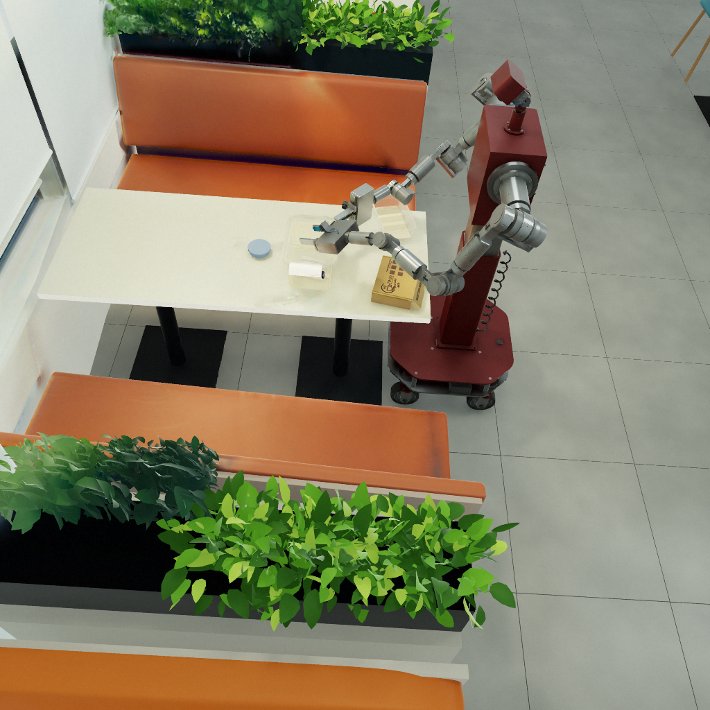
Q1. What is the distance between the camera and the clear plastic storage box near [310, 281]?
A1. 2.33 metres.

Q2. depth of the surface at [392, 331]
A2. 2.82 metres.

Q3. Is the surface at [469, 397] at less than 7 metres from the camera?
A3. Yes.

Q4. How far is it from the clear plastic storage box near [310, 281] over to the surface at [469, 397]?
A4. 1.00 metres.

